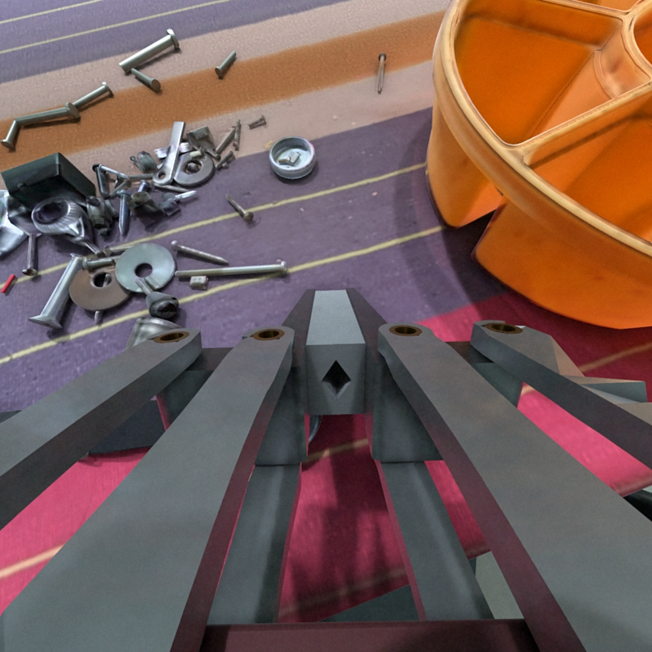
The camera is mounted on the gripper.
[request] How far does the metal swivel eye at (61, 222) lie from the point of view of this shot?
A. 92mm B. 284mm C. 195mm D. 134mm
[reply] D
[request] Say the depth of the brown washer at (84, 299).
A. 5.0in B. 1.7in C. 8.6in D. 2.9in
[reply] A
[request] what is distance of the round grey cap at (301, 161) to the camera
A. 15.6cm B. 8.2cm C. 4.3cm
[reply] A
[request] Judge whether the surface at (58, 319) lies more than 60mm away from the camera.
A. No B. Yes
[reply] B
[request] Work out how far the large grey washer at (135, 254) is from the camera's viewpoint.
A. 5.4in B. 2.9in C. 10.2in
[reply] A
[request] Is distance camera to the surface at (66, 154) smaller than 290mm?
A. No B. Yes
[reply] B
